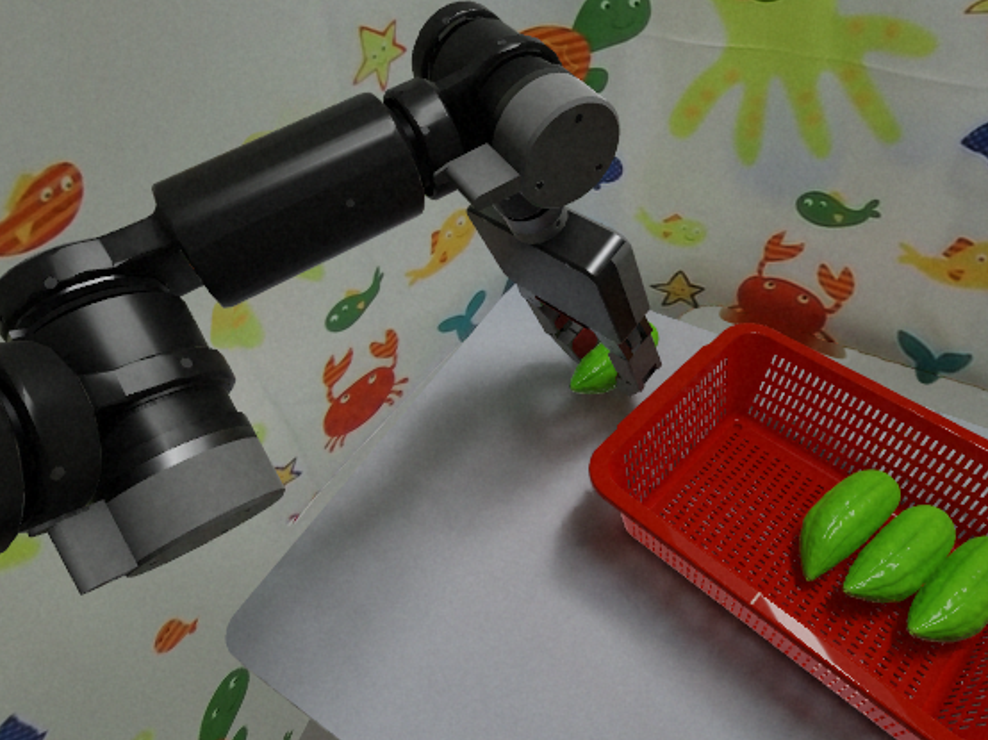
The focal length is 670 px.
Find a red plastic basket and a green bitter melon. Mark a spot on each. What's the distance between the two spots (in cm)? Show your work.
Red plastic basket: at (792, 489), depth ≈ 66.3 cm
Green bitter melon: at (862, 493), depth ≈ 60.1 cm
Gap across the image ≈ 3.6 cm
Depth gap = 66.3 - 60.1 = 6.2 cm
Distance = sqrt(gap across the image^2 + depth gap^2) = sqrt(3.6^2 + 6.2^2) = 7.2 cm
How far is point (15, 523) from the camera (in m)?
0.231
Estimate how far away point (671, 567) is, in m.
0.622
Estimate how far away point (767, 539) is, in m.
0.629
